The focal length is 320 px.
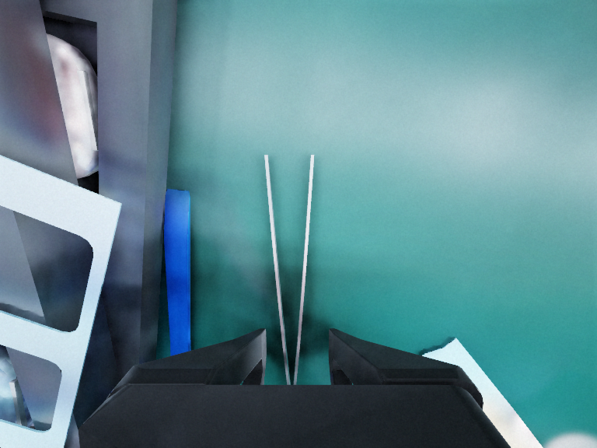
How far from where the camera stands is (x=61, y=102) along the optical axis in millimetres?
93

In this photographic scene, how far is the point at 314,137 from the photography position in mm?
114

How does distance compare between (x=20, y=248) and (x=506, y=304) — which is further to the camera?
(x=506, y=304)

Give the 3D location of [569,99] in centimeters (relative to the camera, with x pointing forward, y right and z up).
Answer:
(10.9, 9.1, 4.2)

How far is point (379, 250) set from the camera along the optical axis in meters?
0.13

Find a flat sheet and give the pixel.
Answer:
(44, 199)

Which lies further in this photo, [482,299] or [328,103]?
[482,299]

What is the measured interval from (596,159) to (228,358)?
0.461ft

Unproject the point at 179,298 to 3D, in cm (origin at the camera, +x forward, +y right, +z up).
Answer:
(13.0, -4.8, -3.0)

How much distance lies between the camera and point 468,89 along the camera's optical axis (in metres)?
0.11

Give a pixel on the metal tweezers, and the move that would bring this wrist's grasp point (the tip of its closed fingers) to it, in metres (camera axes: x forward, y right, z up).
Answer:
(288, 383), offset (0.004, -0.004, -0.019)

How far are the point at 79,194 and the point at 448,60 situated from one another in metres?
0.11

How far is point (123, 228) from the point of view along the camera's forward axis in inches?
4.19

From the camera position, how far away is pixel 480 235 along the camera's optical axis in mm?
126

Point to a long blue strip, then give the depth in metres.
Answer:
[177,327], 0.134 metres

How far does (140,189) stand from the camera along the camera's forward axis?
102 millimetres

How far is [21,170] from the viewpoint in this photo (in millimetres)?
69

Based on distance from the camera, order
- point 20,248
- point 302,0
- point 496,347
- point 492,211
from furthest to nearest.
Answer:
point 496,347 > point 492,211 > point 302,0 > point 20,248

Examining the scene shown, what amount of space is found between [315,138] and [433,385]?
0.08 m

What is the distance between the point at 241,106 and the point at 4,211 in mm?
71
